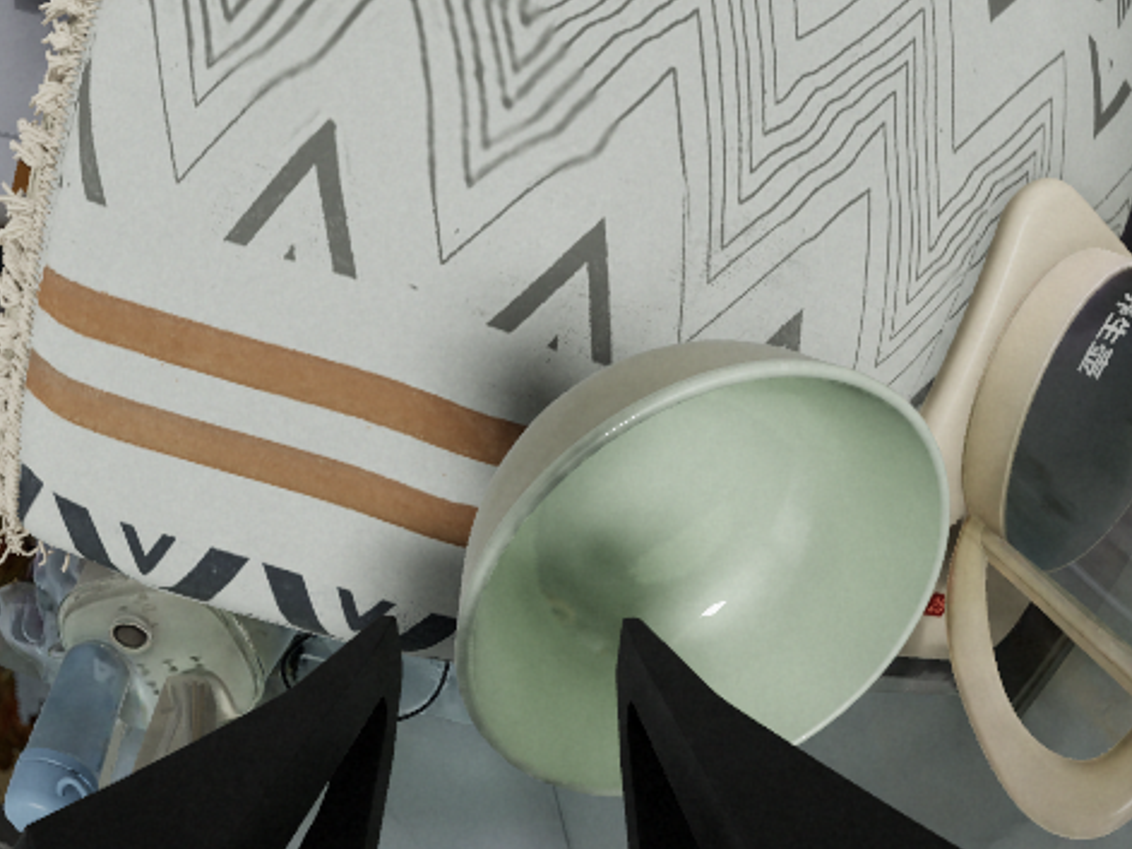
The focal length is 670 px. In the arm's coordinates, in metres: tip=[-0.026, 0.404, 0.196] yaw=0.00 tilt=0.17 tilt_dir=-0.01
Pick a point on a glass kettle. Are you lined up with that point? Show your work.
Glass kettle: pixel (1104, 388)
Spot straight below the gripper: (461, 420)
Error right in the picture ≈ 0.200 m
Error up in the picture ≈ 0.026 m
Picture right, in the arm's axes = (cos(yaw), sin(yaw)) = (cos(0.00), sin(0.00)) = (1.000, 0.000)
Picture up, in the arm's axes = (-sin(yaw), cos(yaw)) = (0.000, 1.000)
Move = error right * picture right + error up * picture up = 0.200 * (1.000, 0.000) + 0.026 * (0.000, 1.000) = (0.200, 0.026) m
Goal = tip + move = (-0.026, 0.404) + (0.200, 0.026) = (0.174, 0.430) m
Length of the move = sqrt(0.200^2 + 0.026^2) = 0.202 m
Lined up (within 0.02 m)? 0.202 >= 0.02, so no
